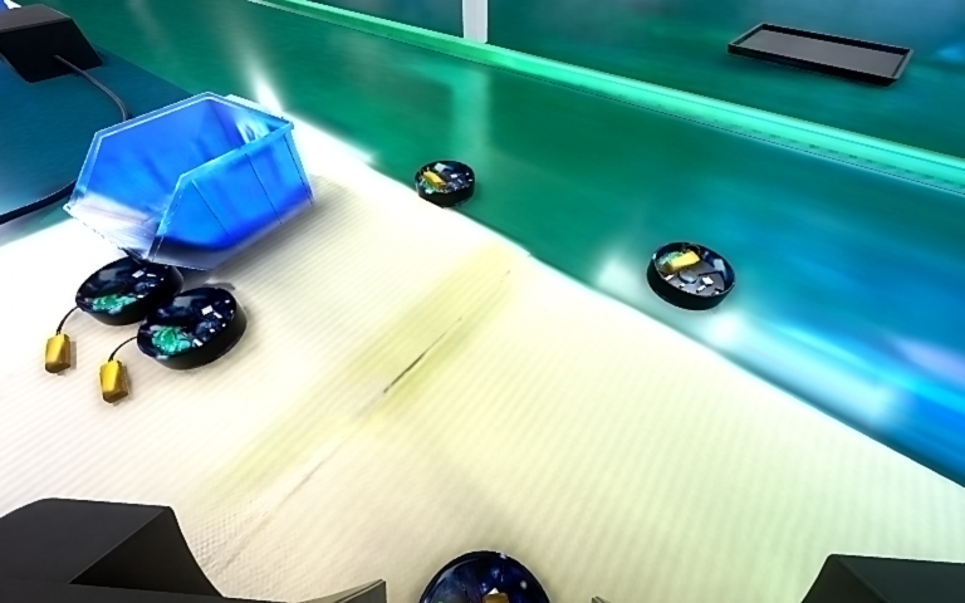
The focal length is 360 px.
The approach depth from the fingertips to pixel [402, 469] is about 2 inches.
In the plane normal to the approach direction, the tool must move to align with the blue bin @ [205, 158] by 11 inches to the left and 8 inches up.
Seen from the wrist camera, pixel [253, 161] is offset from the fingertips by 7 inches to the left.
The yellow battery @ [113, 386] lies at roughly 8 inches from the camera.
In the photo, the yellow battery @ [113, 386] is found to the left of the gripper.
Ignoring sideways offset, the blue bin @ [205, 158] is ahead of the fingertips along the gripper's axis by 9 inches.
In this image, pixel [402, 469] sits on the gripper's left.
Aligning the fingers with pixel [253, 161], as seen in the wrist camera, takes a vertical move of 7 inches up.
